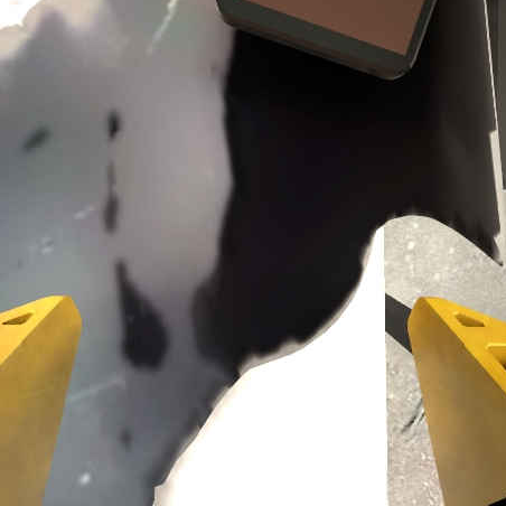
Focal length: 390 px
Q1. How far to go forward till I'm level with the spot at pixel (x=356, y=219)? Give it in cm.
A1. 10.6cm.

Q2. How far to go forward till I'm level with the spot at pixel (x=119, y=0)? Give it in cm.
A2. 17.0cm.

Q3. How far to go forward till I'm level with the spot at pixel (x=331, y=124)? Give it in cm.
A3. 13.9cm.

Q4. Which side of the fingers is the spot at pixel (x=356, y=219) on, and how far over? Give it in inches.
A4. 2.5in to the right.

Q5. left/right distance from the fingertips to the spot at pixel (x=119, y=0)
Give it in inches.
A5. 2.6in to the left.

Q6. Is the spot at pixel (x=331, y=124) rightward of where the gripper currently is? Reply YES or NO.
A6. YES.

